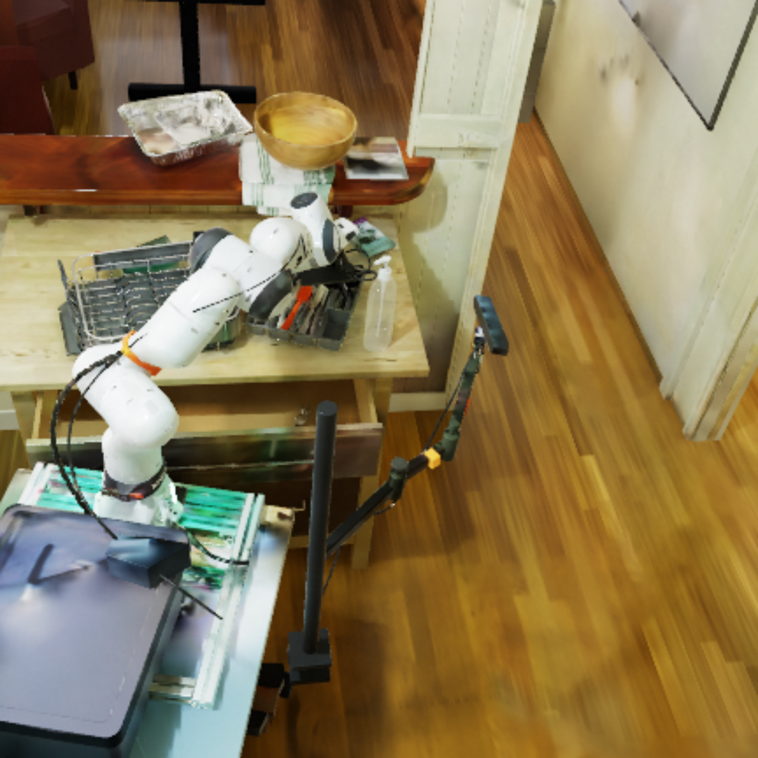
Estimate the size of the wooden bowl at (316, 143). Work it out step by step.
Real size ≈ 28.5 cm
Edge pixels: (256, 130), (356, 130)
Size in the image = 356 − 256 = 100 px
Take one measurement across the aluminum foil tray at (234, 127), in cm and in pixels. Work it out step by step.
Real size ≈ 30.0 cm
Edge pixels: (135, 137), (241, 115)
Size in the image = √((241 − 135)² + (137 − 115)²) = 108 px
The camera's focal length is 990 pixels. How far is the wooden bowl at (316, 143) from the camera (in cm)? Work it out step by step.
Depth = focal length × real size ÷ size in the image = 990 × 28.5 ÷ 100 = 282.1 cm
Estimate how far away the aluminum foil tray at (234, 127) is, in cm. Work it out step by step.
Depth = focal length × real size ÷ size in the image = 990 × 30.0 ÷ 108 = 275.0 cm
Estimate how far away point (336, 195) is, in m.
2.683
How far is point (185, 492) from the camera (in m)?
2.130
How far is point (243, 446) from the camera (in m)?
2.340
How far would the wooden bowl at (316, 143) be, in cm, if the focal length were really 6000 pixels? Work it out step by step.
Depth = focal length × real size ÷ size in the image = 6000 × 28.5 ÷ 100 = 1710.0 cm
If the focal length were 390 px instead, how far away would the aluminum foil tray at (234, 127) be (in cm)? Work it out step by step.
Depth = focal length × real size ÷ size in the image = 390 × 30.0 ÷ 108 = 108.3 cm
